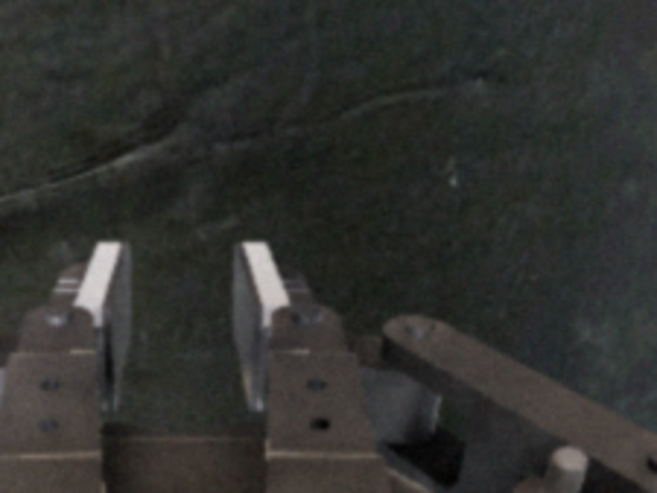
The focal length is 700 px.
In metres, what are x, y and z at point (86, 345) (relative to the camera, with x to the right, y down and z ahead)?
(-0.037, 0.016, 0.102)

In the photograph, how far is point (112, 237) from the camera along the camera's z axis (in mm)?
266

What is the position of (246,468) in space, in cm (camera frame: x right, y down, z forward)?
(-0.9, 2.6, 8.0)

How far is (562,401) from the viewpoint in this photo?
96mm

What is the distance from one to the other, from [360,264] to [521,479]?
20.0 cm

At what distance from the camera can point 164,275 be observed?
0.276 meters

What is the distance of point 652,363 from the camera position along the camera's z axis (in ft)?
1.142

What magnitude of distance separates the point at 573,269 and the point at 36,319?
0.264m

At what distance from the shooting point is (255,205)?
10.78 inches

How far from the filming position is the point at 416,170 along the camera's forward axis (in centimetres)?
28.3

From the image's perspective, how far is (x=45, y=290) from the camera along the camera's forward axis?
26.8cm

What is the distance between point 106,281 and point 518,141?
0.208 meters

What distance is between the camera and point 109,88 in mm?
247

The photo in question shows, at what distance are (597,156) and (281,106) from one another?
14.5cm

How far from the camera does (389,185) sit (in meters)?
0.282

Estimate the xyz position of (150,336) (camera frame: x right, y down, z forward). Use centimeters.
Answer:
(-7.4, 3.9, 28.4)

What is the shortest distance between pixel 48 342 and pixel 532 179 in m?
0.239
